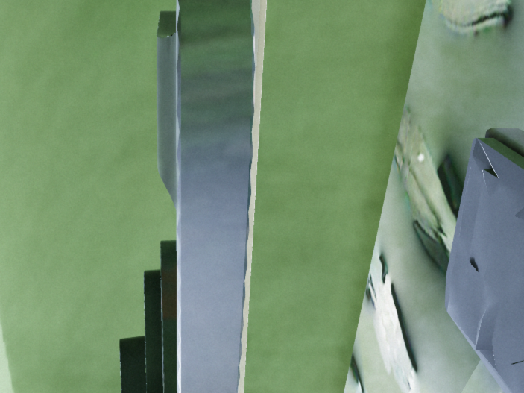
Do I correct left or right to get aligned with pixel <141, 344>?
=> Confirmed: left.
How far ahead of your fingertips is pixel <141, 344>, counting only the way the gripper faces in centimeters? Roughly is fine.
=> Roughly 24 centimetres.
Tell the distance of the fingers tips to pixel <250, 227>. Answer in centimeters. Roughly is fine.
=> The fingertips are 4 centimetres from pixel <250, 227>.
